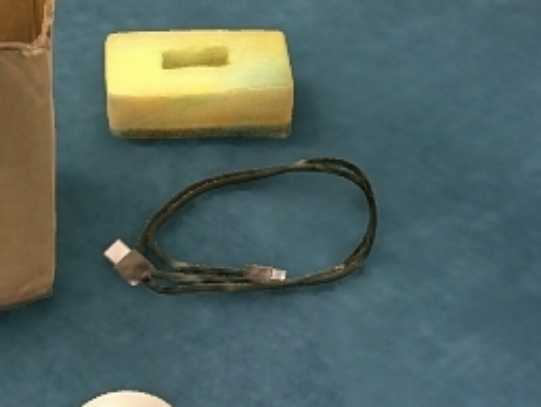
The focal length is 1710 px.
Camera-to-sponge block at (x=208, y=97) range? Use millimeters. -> 1014 mm
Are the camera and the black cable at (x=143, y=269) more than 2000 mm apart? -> no
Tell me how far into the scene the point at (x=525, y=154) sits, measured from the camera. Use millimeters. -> 1038 mm
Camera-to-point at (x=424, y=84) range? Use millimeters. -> 1093 mm
